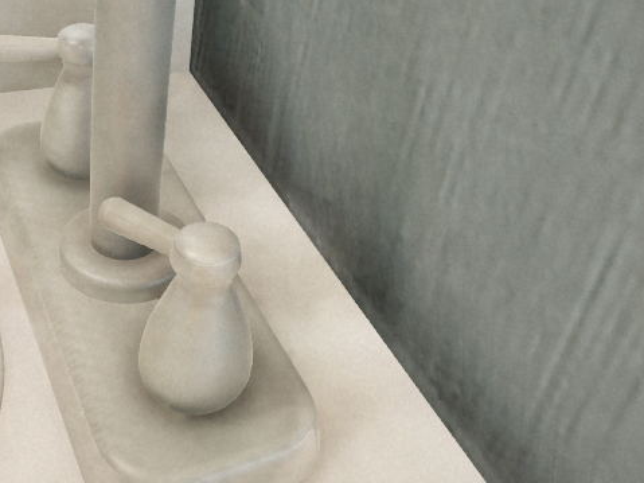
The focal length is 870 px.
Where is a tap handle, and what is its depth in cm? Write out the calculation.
Position in the image: (191, 345)
Opposite edges: (167, 223), (217, 410)
Span in pixels = √((217 − 167)² + (410 − 223)²) = 194 px
True span ≈ 4.7 cm
Depth = focal length × true span ÷ span in pixels = 870 × 4.7 ÷ 194 = 21.1 cm
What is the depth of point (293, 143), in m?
0.298
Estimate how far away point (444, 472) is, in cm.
22.7
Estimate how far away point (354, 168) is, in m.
0.263
